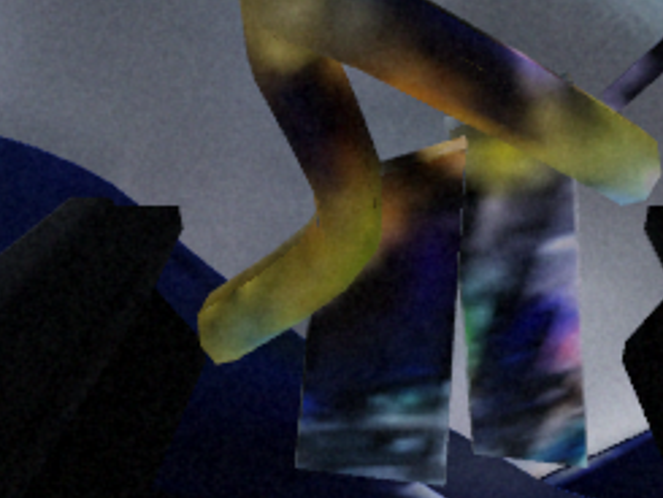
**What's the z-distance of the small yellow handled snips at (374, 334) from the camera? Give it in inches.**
3.0 inches

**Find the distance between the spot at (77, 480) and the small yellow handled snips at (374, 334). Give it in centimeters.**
3.2 centimeters

